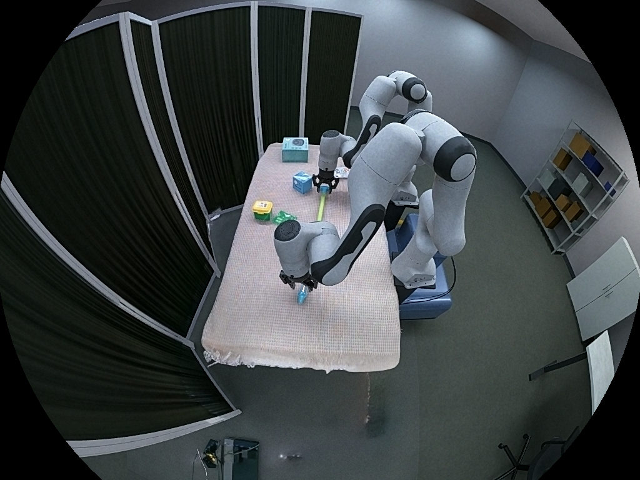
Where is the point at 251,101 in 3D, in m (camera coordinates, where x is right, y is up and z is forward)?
(-0.468, 0.946, 1.275)

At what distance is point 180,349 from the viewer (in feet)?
3.33

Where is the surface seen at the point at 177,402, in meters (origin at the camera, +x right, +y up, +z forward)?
(-0.546, -0.620, 0.569)

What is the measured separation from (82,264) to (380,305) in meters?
1.15

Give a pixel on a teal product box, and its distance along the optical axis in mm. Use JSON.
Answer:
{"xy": [296, 151], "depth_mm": 1281}

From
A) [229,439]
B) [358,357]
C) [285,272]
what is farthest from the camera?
[229,439]

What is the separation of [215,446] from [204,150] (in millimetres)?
2055

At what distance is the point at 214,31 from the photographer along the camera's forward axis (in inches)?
30.95

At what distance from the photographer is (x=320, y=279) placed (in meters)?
0.54

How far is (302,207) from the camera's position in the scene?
1.12m

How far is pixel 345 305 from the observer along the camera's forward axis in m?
0.83

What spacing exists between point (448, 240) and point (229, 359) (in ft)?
2.69

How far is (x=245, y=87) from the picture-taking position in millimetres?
1176

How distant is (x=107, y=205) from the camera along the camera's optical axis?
54.4 cm

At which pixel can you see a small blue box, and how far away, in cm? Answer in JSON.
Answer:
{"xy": [302, 180], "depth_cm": 111.9}

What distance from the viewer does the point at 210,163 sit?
4.963ft

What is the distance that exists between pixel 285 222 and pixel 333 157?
508 mm

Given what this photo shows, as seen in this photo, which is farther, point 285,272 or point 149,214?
point 149,214

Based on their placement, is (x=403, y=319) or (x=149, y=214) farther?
(x=403, y=319)
